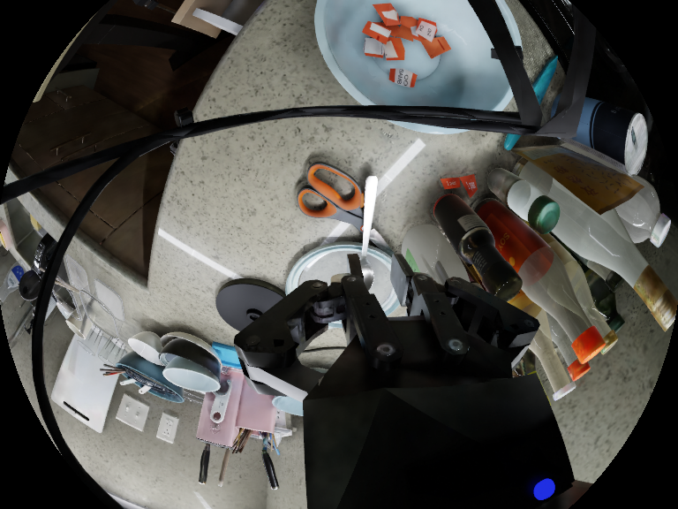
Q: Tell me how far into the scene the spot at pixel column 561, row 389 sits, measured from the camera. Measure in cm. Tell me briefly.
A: Along the camera's viewing axis, the spot at pixel column 561, row 389 is 13.4 centimetres out.
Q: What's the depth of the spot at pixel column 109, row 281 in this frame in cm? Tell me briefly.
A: Along the camera's viewing axis, the spot at pixel column 109, row 281 is 37.2 centimetres out.
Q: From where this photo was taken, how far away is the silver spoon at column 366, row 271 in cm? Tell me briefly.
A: Along the camera's viewing axis, the silver spoon at column 366, row 271 is 35.6 centimetres out.
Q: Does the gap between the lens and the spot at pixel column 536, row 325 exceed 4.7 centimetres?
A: Yes.
